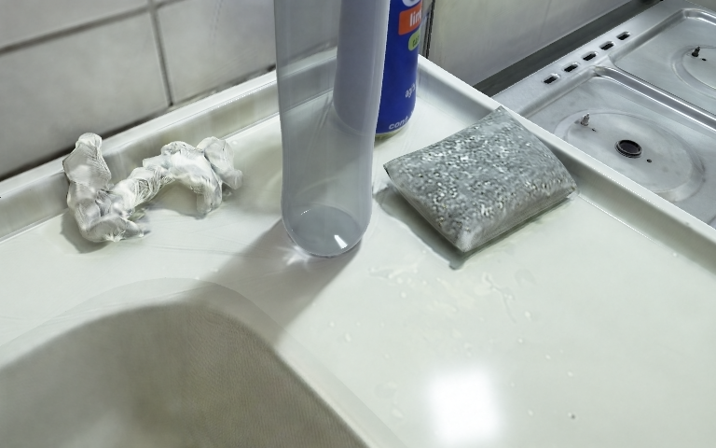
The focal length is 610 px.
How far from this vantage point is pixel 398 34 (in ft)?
1.42

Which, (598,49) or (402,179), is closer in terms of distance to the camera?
(402,179)

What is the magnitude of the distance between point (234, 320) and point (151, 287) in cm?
5.7

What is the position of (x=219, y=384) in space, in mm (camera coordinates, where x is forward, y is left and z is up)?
(394, 89, -103)

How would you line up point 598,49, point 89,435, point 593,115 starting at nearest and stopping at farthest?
point 89,435
point 593,115
point 598,49

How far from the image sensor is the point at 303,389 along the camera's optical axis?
1.119 feet

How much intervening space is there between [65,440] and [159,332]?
85 millimetres

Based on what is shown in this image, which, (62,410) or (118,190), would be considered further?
(118,190)

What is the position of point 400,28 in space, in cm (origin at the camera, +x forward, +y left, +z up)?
(43.0, -3.0, 13.7)

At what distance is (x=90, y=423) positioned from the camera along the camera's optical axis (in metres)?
0.38

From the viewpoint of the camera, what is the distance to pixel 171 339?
0.39 metres

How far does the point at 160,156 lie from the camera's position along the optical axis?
430 millimetres

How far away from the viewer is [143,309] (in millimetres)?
373

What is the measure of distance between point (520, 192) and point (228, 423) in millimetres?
246

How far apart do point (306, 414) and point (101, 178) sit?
0.20 meters

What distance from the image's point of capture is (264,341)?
35.6 cm

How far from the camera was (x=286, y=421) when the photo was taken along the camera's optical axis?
360 mm
